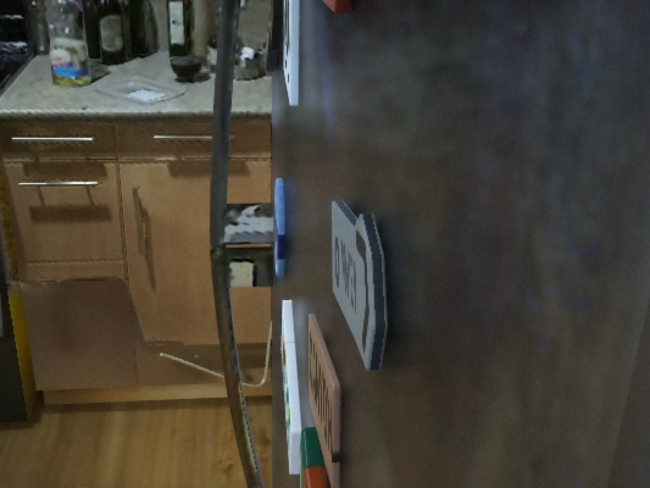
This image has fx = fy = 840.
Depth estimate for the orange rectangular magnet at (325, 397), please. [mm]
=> 323 mm
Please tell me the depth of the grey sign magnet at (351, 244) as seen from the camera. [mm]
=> 238 mm
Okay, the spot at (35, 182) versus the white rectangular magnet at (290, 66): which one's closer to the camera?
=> The white rectangular magnet at (290, 66)
